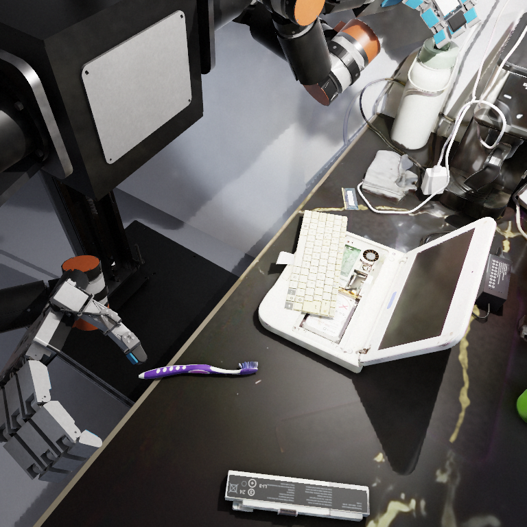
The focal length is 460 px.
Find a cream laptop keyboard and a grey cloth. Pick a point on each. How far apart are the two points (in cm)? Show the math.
Cream laptop keyboard: at (314, 280), depth ≈ 85.4 cm
Grey cloth: at (393, 176), depth ≈ 105.5 cm
Gap across the image ≈ 31.0 cm
Depth gap = 105.5 - 85.4 = 20.1 cm
Straight-line distance = √(gap across the image² + depth gap²) = √(31.0² + 20.1²) = 36.9 cm
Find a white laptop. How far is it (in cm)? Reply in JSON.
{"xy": [390, 280], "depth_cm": 86.2}
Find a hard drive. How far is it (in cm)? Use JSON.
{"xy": [340, 323], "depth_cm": 81.0}
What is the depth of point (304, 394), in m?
0.747
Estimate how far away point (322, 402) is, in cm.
74.0
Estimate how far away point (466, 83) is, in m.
1.067
